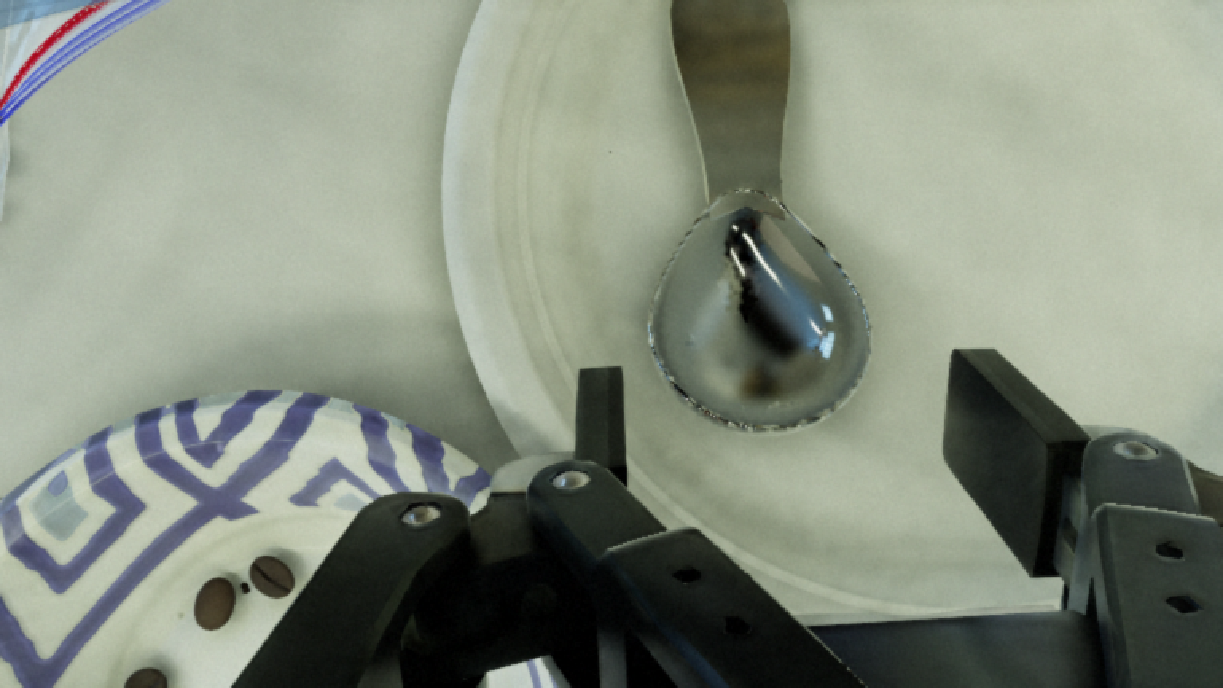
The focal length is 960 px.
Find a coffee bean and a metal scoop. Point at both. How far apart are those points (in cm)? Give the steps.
Coffee bean: at (265, 580), depth ≈ 21.5 cm
Metal scoop: at (766, 327), depth ≈ 22.4 cm
Difference across the image ≈ 12.7 cm
Depth difference = 22.4 − 21.5 = 0.9 cm
Straight-line distance = √(difference across the image² + depth difference²) = √(12.7² + 0.9²) = 12.7 cm
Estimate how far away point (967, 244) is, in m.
0.231
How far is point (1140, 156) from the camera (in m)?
0.234
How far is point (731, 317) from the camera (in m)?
0.225
